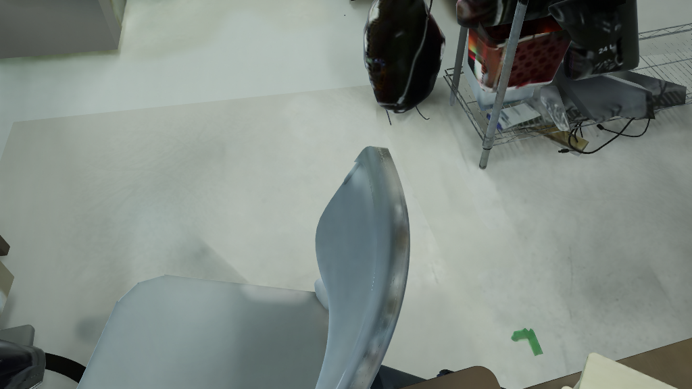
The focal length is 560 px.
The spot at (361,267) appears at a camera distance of 672 mm.
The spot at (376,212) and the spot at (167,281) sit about 587 mm from each other.
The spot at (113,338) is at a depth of 999 mm.
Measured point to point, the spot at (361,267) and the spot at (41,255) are 1366 mm apart.
